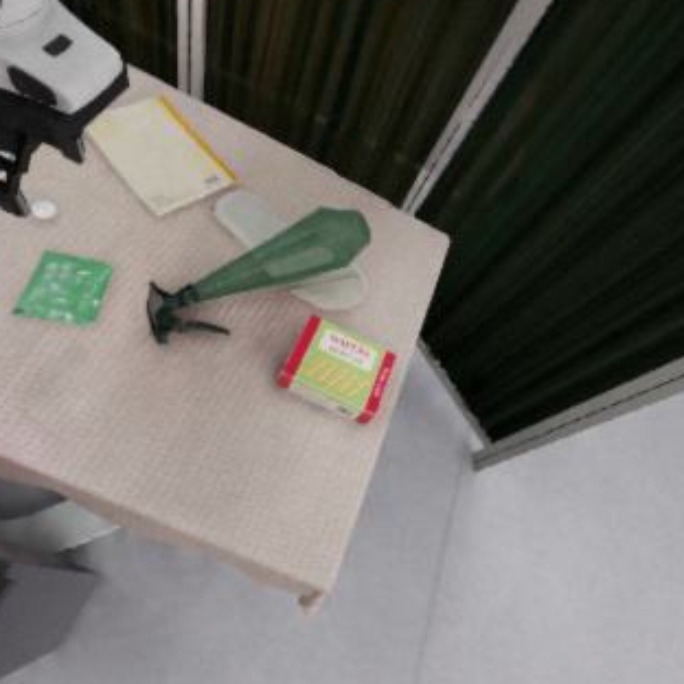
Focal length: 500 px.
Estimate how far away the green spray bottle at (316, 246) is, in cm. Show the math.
Actual span ~ 22.7 cm
Endpoints: (233, 295), (366, 217)
Span in the image = sqrt((366 - 233)**2 + (295 - 217)**2) = 154 px
Depth = focal length * actual span / span in the image = 500 * 22.7 / 154 = 73.7 cm
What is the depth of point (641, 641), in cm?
143.5
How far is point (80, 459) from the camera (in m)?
0.57
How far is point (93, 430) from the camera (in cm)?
59.0
